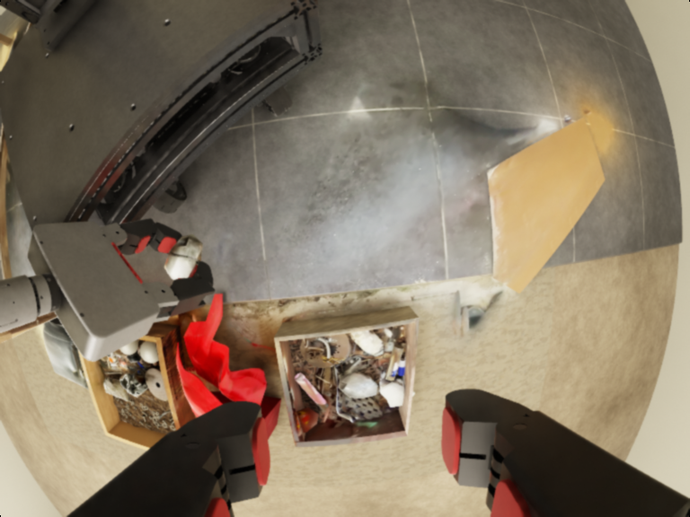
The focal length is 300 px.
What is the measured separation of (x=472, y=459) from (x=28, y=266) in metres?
1.376

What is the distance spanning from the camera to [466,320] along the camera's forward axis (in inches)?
28.36

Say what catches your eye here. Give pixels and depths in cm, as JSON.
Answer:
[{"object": "red cloth bag", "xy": [218, 372], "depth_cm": 64.5}, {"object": "brown perforated disc", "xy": [341, 347], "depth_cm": 67.9}]

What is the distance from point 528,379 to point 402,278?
1.816ft

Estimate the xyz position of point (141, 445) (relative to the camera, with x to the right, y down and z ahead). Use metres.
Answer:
(-0.647, 0.595, 0.652)

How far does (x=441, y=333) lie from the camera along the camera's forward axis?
72.3cm

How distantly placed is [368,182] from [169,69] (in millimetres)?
485

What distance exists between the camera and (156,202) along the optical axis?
21.02 inches

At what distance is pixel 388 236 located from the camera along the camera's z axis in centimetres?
67.2

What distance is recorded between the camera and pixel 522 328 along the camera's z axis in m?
0.728

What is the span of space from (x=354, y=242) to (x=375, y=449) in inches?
24.47

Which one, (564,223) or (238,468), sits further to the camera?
(564,223)

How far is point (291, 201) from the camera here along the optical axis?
0.659 meters

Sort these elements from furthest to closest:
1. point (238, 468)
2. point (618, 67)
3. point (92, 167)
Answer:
1. point (618, 67)
2. point (92, 167)
3. point (238, 468)

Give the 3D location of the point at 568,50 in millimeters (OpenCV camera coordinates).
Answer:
(742, -692, 610)

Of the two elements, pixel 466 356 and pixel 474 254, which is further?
pixel 466 356

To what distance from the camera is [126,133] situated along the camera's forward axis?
255 mm

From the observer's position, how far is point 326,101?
0.633 m
